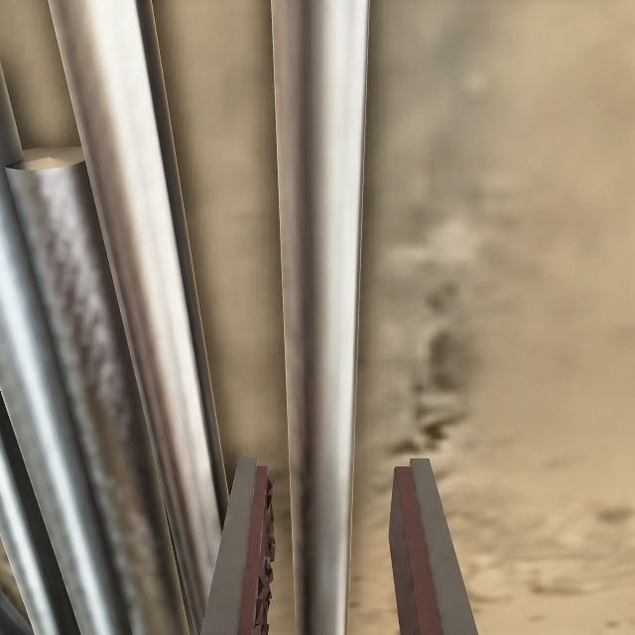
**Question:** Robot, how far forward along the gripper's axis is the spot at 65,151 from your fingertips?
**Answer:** 0.7 cm

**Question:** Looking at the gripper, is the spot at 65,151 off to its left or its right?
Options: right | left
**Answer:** left

